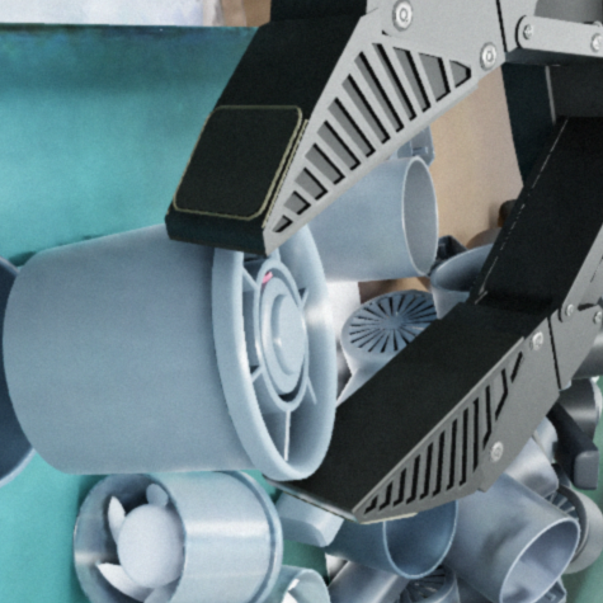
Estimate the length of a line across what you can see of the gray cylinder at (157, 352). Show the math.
Physical size ≈ 7.8 cm
Edges: (2, 352), (336, 352)
Apparent size = 336 − 2 = 334 px
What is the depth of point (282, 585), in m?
0.371
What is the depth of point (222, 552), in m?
0.329
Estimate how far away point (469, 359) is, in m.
0.220
